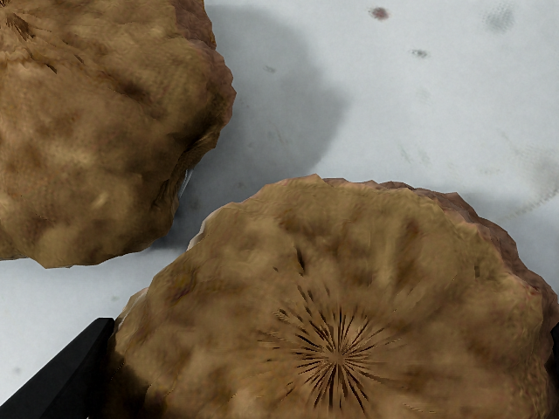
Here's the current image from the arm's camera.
nearer the camera, the point at x=218, y=170 or the point at x=162, y=77 - The point at x=162, y=77.
the point at x=32, y=274 depth - 16 centimeters.
the point at x=455, y=55 distance to camera - 19 centimeters.
the point at x=71, y=61 depth from viewpoint - 12 centimeters.
distance the point at x=218, y=170 to the point at x=162, y=77 - 5 centimeters.
depth to the point at x=102, y=271 - 16 centimeters.
depth to the point at x=322, y=74 - 19 centimeters.
the point at x=32, y=274 / the point at x=102, y=271 distance - 2 centimeters.
